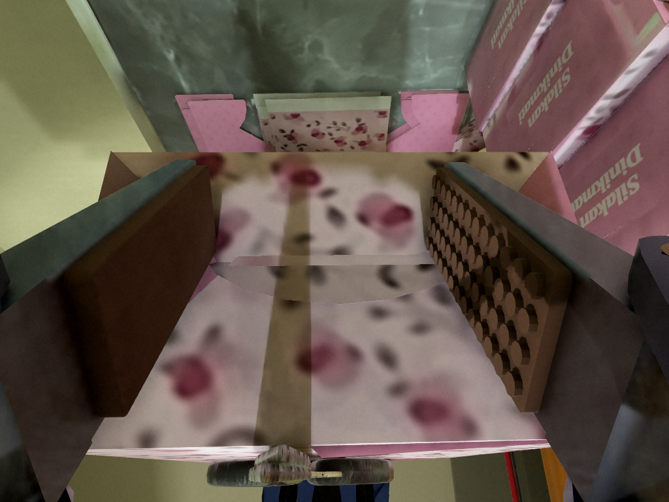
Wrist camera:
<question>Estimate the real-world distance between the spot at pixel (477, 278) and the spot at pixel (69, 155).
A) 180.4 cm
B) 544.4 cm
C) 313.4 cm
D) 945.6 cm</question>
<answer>A) 180.4 cm</answer>
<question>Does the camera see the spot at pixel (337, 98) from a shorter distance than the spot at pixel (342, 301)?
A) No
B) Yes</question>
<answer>A) No</answer>
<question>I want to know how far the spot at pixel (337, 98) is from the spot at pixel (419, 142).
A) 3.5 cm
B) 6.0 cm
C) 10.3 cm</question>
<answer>C) 10.3 cm</answer>
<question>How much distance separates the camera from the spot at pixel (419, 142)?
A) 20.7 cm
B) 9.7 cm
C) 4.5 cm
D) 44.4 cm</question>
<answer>D) 44.4 cm</answer>
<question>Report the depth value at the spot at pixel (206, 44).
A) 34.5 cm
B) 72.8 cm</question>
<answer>A) 34.5 cm</answer>
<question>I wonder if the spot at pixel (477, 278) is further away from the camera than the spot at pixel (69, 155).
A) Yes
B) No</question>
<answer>B) No</answer>
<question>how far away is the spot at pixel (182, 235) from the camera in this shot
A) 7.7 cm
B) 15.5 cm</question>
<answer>A) 7.7 cm</answer>
